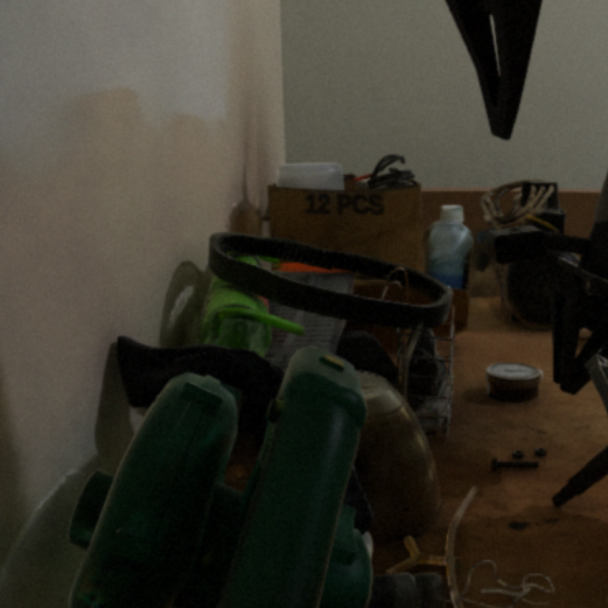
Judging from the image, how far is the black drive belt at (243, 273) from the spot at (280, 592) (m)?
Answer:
0.405 m
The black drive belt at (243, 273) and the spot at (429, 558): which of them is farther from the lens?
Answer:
The black drive belt at (243, 273)
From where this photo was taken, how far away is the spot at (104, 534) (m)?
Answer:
0.289 m
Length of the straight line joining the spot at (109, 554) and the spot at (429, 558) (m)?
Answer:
0.239 m
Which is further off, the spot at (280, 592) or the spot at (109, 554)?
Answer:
The spot at (109, 554)
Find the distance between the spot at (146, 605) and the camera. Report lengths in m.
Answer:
0.290 m
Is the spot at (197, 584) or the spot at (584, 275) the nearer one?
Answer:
The spot at (197, 584)
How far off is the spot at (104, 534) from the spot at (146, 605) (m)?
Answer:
0.037 m
